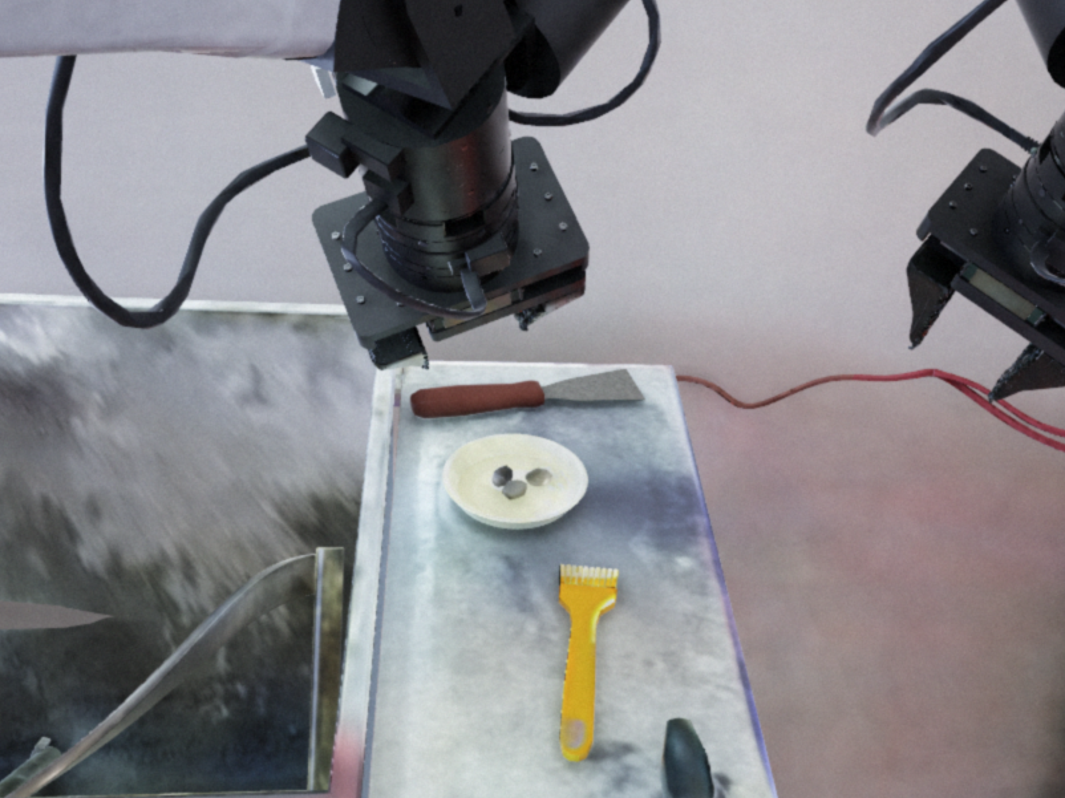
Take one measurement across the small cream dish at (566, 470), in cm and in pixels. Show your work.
Actual size ≈ 8.3 cm
Opposite edges: (443, 481), (587, 481)
Apparent size = 587 - 443 = 144 px
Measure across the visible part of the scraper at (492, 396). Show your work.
Actual size ≈ 15.3 cm
Opposite edges: (410, 404), (635, 384)
Apparent size = √((635 - 410)² + (404 - 384)²) = 226 px
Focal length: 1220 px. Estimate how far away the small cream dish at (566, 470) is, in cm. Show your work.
Distance from the camera = focal length × actual size / apparent size = 1220 × 8.3 / 144 = 70.3 cm
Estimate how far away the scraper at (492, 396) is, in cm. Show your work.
Distance from the camera = focal length × actual size / apparent size = 1220 × 15.3 / 226 = 82.6 cm
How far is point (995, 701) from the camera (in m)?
1.135
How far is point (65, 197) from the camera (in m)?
0.818
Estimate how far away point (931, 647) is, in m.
1.091
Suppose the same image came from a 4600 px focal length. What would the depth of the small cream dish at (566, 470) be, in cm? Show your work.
Distance from the camera = focal length × actual size / apparent size = 4600 × 8.3 / 144 = 265.1 cm
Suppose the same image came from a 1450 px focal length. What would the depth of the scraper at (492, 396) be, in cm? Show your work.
Distance from the camera = focal length × actual size / apparent size = 1450 × 15.3 / 226 = 98.2 cm
